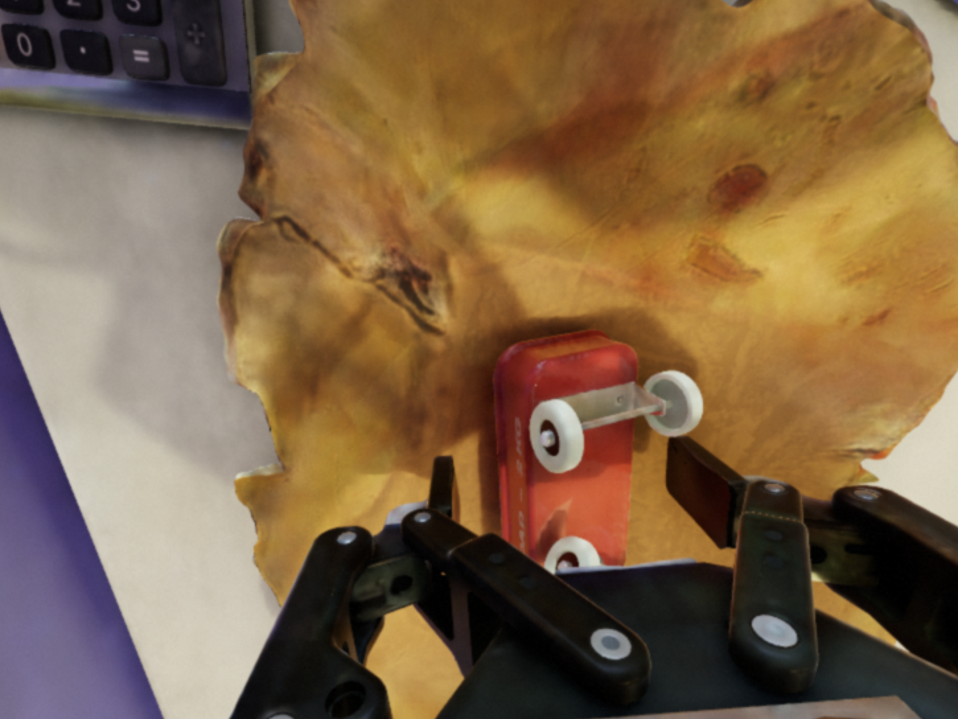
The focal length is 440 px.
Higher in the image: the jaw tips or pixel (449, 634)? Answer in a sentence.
In the image, the jaw tips appear higher than pixel (449, 634).
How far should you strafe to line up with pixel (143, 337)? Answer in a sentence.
Lining my fingers up with pixel (143, 337) takes a sideways move of 16.0 centimeters to the left.
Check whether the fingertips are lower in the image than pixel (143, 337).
Yes.
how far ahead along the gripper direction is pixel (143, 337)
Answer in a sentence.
Along the tool axis, pixel (143, 337) sits beyond the tool tip by 2.3 centimeters.
